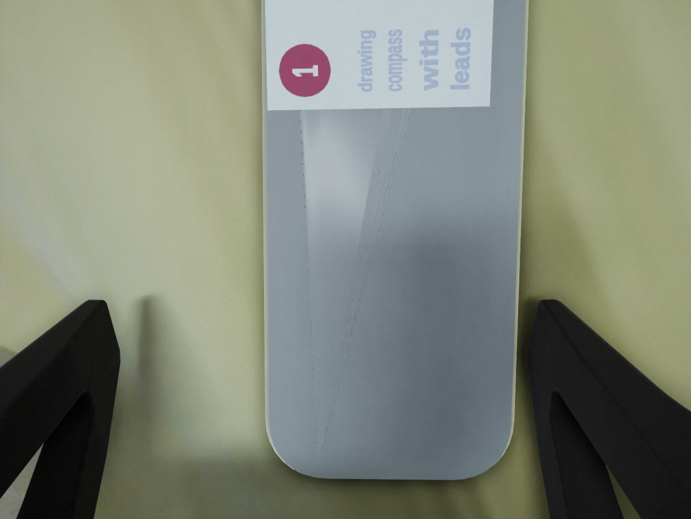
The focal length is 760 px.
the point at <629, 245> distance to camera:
14.2cm
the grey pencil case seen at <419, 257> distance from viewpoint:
12.6cm
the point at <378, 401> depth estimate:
12.9cm
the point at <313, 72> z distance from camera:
12.2cm
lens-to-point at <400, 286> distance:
12.7cm
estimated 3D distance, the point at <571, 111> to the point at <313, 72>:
5.0cm
